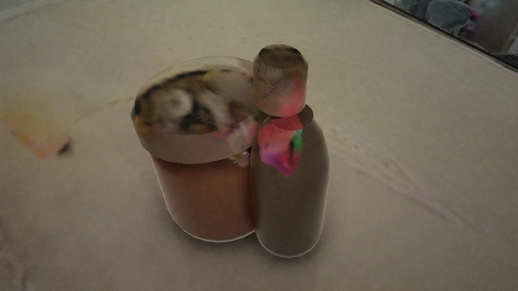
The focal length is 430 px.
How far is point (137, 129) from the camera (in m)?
0.190
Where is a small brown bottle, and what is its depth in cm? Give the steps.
Position in the image: (283, 197)
Edges: (250, 181), (329, 181)
Span in pixels = 329 - 250 = 79 px
Real span ≈ 3.8 cm
Distance from the camera = focal length × real span / span in pixels = 430 × 3.8 / 79 = 20.7 cm
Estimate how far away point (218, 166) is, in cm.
20.1
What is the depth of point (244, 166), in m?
0.205
